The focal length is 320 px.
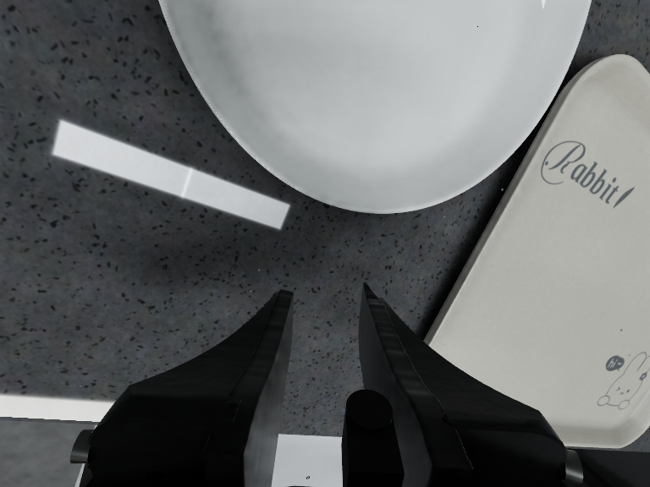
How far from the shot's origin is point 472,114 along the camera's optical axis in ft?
0.551

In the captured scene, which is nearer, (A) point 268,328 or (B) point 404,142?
(A) point 268,328

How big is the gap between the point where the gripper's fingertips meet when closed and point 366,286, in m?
0.019

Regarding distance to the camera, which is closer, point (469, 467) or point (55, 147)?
point (469, 467)

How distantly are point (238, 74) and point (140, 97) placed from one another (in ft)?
0.130

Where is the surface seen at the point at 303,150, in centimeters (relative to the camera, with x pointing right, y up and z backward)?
(-1.0, 4.3, -14.5)

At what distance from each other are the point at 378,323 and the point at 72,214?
0.131 meters

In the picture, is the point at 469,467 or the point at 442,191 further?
the point at 442,191

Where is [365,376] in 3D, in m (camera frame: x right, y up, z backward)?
(0.014, -0.046, -0.109)

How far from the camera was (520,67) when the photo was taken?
0.163 meters

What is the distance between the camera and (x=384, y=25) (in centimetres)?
14.0

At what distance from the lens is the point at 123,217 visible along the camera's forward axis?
0.451ft

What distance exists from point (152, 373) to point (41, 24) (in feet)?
0.511

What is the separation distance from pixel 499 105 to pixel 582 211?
0.399ft

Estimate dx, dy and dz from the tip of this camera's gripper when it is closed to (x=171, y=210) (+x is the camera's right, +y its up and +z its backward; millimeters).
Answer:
(-71, 43, -18)

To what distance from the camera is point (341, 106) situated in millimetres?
146

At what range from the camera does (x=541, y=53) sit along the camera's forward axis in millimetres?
158

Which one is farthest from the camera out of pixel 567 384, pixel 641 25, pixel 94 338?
pixel 567 384

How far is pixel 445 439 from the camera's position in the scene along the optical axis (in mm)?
49

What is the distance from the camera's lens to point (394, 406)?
0.068 meters

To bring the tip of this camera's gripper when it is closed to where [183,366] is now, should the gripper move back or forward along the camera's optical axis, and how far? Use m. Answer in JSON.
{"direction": "back", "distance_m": 0.056}

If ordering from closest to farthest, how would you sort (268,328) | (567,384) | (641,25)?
(268,328) < (641,25) < (567,384)

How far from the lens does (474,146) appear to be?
6.58 inches

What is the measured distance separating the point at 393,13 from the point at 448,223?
11.5 cm

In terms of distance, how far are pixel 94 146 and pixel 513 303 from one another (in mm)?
272

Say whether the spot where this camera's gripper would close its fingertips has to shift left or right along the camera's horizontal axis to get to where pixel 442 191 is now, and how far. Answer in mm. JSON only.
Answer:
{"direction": "right", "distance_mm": 57}

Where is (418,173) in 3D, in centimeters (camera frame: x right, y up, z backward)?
(4.9, 3.7, -16.5)
